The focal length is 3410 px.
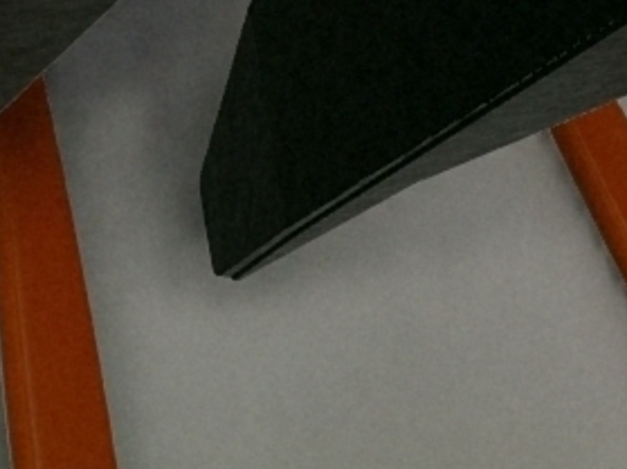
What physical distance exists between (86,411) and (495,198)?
0.224 ft

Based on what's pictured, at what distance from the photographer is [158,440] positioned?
0.351m

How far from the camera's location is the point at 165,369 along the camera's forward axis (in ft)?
1.166

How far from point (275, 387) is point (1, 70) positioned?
84 mm

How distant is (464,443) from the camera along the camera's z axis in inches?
14.58

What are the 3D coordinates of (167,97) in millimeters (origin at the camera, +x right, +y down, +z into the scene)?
(-16, -15, 370)

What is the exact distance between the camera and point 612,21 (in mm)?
313

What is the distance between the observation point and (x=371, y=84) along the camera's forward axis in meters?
0.330

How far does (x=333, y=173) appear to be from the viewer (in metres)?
0.334

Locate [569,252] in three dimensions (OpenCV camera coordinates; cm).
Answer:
(2.9, 0.2, 38.9)

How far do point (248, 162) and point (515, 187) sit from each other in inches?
2.01

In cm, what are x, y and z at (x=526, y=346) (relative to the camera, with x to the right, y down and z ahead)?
(2.4, 1.2, 38.0)

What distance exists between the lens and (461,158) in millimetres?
329

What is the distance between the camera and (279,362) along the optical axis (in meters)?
0.363

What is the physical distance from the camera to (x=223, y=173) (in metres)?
0.351
